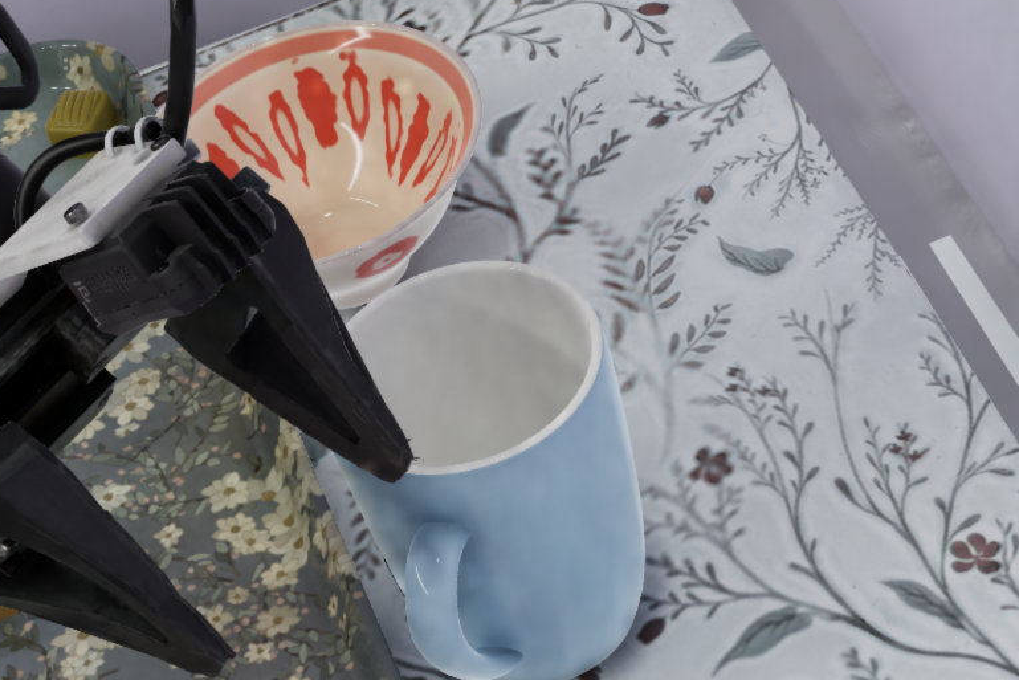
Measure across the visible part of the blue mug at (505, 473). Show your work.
Physical size ≈ 8.0 cm
Opposite edges: (356, 503), (632, 448)
Size in pixels = √((632 − 356)² + (503 − 448)²) = 281 px
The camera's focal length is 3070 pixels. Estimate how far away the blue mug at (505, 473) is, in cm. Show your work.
Distance = focal length × physical size / size in pixels = 3070 × 8.0 / 281 = 87.4 cm
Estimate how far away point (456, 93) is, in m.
1.03
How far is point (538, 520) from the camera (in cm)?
85.4
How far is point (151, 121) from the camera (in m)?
0.74
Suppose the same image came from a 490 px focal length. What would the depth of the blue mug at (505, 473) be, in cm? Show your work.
Distance = focal length × physical size / size in pixels = 490 × 8.0 / 281 = 14.0 cm
